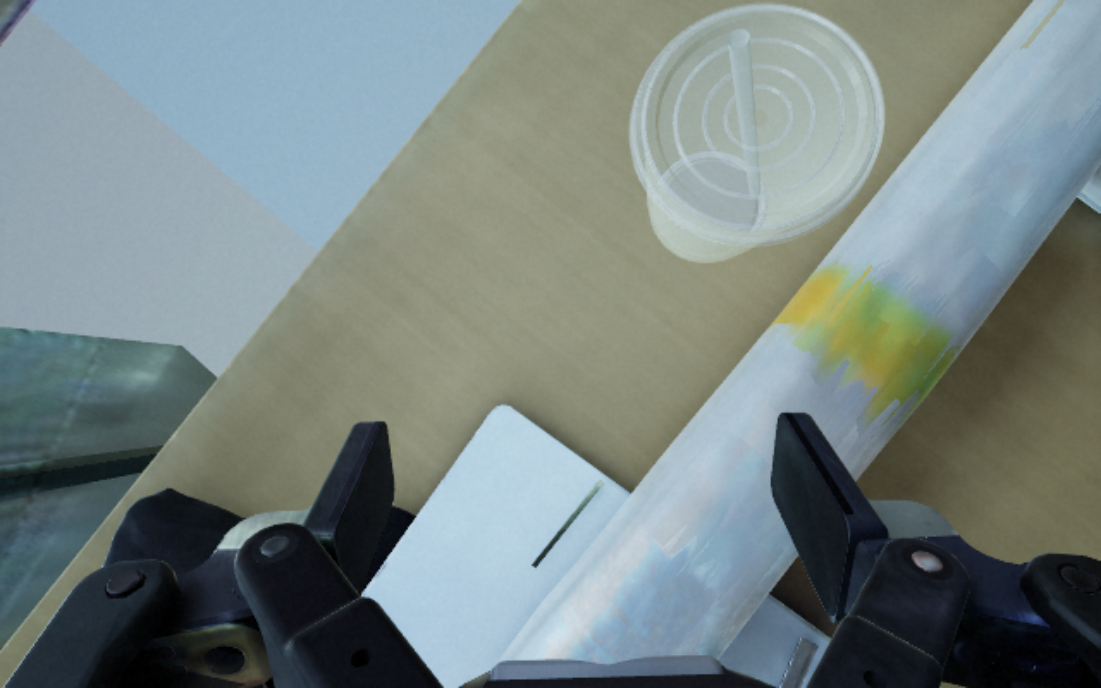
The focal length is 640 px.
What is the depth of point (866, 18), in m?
0.363
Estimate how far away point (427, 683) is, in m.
0.073
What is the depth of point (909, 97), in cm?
35.9
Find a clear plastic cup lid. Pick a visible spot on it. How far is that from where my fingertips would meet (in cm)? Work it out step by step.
Where the fingertips would meet: pixel (581, 417), depth ≈ 15.5 cm
Clear plastic cup lid: pixel (814, 85), depth ≈ 24.7 cm
Forward = object depth - fingertip depth = 24.7 - 15.5 = 9.2 cm
Right of the fingertips ≈ 9.5 cm
Down from the fingertips ≈ -11.8 cm
Straight-line distance = √(forward² + right² + down²) = √(9.2² + 9.5² + (-11.8)²) = 17.7 cm
